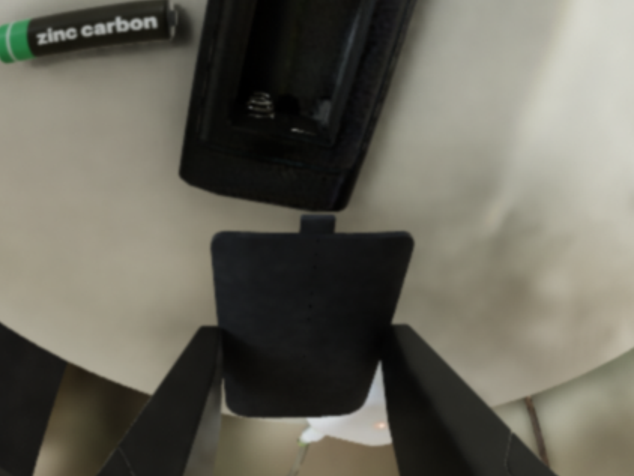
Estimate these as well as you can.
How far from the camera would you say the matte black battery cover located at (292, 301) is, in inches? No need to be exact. Roughly 3 inches
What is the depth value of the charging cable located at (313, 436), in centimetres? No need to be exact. Roughly 20 centimetres
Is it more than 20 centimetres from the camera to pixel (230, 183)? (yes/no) No
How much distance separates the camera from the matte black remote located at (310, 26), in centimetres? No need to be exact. Roughly 9 centimetres
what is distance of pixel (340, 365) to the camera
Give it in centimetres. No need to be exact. Roughly 10 centimetres
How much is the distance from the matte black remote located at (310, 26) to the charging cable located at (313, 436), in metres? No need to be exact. Roughly 0.18 metres
